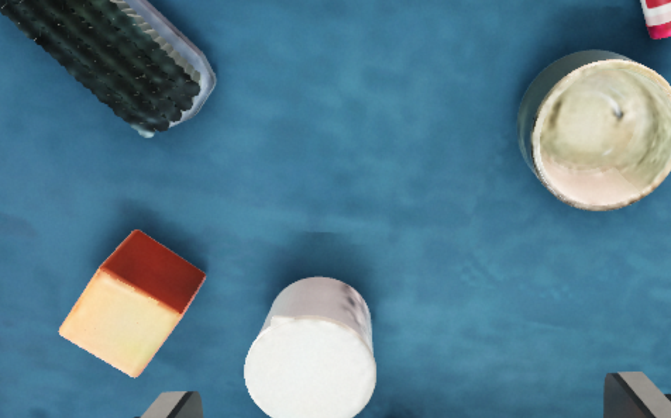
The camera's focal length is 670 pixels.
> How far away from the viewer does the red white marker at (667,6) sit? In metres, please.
About 0.249 m
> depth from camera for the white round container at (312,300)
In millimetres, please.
About 290 mm
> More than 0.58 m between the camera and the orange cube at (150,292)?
No
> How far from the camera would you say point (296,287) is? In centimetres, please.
About 30.8 cm
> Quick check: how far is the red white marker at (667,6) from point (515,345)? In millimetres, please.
About 169 mm
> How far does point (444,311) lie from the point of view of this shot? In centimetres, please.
About 31.9 cm
